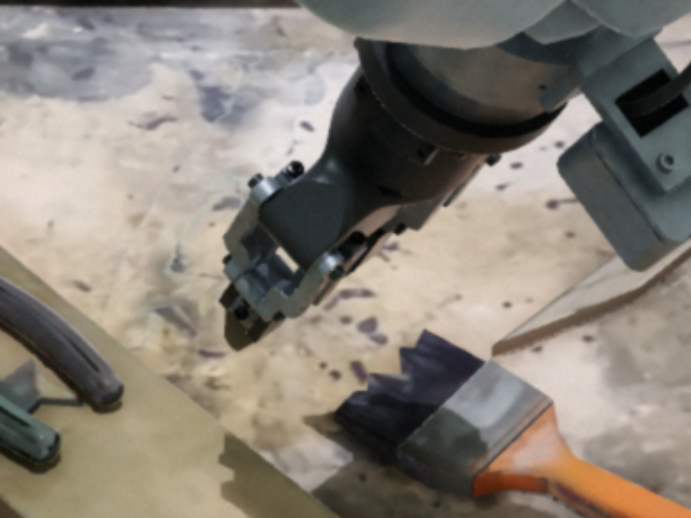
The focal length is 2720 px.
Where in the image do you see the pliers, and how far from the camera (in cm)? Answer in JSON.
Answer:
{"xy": [64, 343], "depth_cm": 103.3}

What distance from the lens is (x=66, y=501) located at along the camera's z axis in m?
0.992

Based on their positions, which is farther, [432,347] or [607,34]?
[432,347]

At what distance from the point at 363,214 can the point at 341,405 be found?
19.8 centimetres

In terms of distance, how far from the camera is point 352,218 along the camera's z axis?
34.06 inches

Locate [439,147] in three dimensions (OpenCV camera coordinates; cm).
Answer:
(2.9, -3.4, 83.0)

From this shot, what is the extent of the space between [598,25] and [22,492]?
0.349 m

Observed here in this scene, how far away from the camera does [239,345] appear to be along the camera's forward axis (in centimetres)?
97.1

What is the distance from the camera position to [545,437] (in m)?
1.031

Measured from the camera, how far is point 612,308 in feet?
3.606

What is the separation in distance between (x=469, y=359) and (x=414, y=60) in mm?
283

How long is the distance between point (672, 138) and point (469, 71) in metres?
0.061

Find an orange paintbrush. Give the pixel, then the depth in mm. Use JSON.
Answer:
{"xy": [453, 395], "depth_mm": 1046}

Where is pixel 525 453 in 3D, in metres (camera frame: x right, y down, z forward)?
(0.068, 0.073, 1.026)

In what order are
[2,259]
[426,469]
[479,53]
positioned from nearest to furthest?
[479,53]
[426,469]
[2,259]

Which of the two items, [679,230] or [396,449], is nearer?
[679,230]

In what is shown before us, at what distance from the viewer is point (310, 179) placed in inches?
34.07

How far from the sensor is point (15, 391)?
1.029m

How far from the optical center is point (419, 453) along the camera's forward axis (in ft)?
3.361
